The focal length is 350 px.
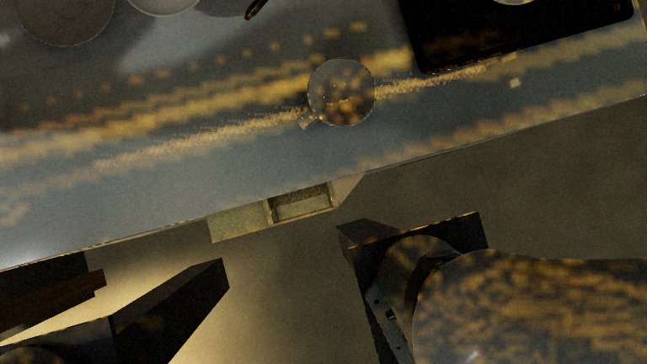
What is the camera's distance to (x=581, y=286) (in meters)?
0.181

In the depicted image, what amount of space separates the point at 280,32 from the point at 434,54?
266 mm

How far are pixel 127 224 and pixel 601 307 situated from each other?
0.598 metres

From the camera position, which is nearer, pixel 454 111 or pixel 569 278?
pixel 569 278

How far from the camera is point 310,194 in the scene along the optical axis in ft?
1.979

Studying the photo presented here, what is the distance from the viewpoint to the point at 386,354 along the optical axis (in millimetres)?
566

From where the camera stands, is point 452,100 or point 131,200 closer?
point 131,200

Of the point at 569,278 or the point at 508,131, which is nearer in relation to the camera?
the point at 569,278

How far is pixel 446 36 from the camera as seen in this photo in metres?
0.604

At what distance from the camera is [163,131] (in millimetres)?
572

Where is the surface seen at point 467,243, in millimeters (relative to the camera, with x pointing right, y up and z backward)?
(241, -102, -582)

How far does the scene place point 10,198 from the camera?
555 mm

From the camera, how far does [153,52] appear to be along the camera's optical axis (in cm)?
57.7

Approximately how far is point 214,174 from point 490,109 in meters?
0.483

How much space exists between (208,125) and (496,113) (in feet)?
1.612

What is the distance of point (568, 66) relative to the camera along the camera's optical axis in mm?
617

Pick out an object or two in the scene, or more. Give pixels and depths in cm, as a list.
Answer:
- cup [352, 97]: 58.1 cm

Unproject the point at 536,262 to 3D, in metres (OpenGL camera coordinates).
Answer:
(0.125, -0.047, -0.205)
